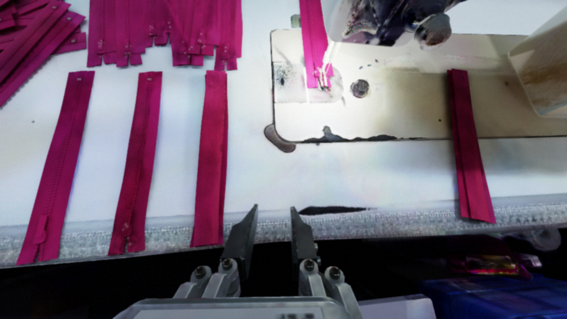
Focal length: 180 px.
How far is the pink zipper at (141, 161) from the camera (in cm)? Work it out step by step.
Real span ~ 20.8 cm
Endpoints: (127, 244), (157, 71)
Span in pixels = sqrt((157 - 127)**2 + (244 - 71)**2) = 176 px
Depth = focal length * real span / span in pixels = 180 * 20.8 / 176 = 21.3 cm
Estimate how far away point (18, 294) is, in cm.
54.8
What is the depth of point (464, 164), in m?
0.22
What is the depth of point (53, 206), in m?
0.19
